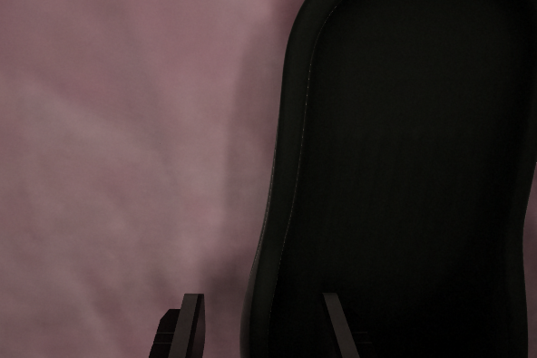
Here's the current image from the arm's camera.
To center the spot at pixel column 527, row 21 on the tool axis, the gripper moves 8.3cm right and 10.4cm up.
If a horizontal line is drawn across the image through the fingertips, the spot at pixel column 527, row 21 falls above it.
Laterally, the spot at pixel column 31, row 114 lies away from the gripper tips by 8.8cm left.
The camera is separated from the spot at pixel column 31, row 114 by 14.2cm.
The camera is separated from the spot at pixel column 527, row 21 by 11.6cm.
